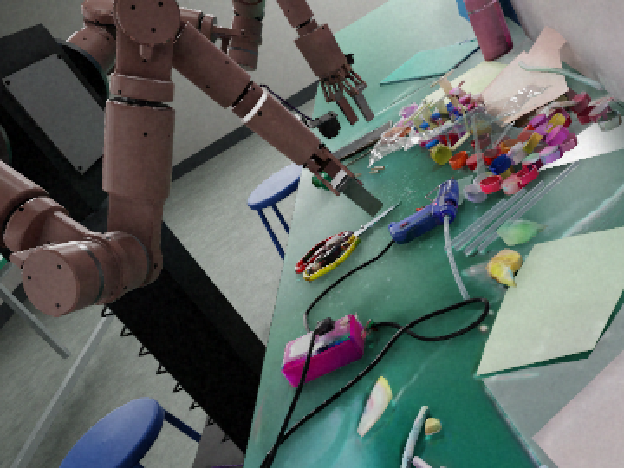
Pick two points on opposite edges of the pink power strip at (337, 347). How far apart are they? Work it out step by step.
Physical span ≈ 4.5 cm
Edge pixels: (330, 331), (345, 365)
Span in the image = √((345 − 330)² + (365 − 331)²) = 37 px
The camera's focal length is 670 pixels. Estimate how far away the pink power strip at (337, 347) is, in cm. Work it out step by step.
Distance = focal length × physical span / span in the image = 670 × 4.5 / 37 = 81.5 cm
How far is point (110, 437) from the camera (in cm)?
165.7
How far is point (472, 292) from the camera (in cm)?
77.9
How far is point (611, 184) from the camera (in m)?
0.810
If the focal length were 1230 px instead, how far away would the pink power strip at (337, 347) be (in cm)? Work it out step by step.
Distance = focal length × physical span / span in the image = 1230 × 4.5 / 37 = 149.6 cm
